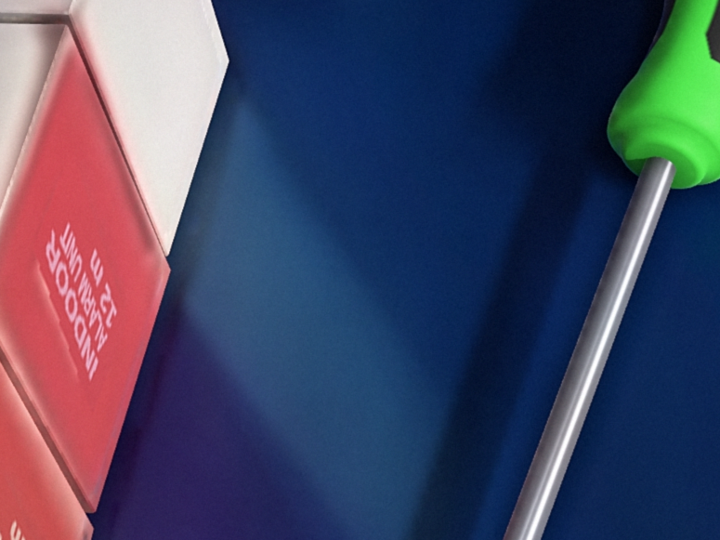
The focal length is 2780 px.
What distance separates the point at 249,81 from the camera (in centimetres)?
48.5

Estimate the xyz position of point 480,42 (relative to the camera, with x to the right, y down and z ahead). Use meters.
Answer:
(0.021, -0.039, 0.483)

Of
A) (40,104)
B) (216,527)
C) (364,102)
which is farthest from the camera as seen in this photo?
(364,102)

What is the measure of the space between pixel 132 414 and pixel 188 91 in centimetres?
5.6

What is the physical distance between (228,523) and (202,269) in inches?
1.94

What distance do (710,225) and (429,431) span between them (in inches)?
2.31

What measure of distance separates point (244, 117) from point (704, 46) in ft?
0.269

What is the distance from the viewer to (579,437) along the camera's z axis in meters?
0.435

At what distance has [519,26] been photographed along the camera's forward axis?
0.484 meters

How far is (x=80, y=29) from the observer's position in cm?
41.1

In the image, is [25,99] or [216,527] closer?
[25,99]

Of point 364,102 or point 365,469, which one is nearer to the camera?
point 365,469

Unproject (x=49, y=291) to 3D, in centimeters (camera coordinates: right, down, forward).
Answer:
(-4.5, 0.3, 40.8)

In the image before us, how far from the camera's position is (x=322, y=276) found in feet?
1.506

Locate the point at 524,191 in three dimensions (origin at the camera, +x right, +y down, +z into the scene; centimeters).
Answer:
(2.7, -1.3, 46.3)

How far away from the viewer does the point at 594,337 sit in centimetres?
43.0

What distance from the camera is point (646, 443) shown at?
0.433 m

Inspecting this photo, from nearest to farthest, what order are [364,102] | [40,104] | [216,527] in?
[40,104] < [216,527] < [364,102]

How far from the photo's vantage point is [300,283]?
0.459 metres

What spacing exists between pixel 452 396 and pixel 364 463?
0.018 metres

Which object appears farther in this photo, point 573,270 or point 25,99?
point 573,270

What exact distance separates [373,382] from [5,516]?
75 millimetres

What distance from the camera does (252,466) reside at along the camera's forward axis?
440 millimetres
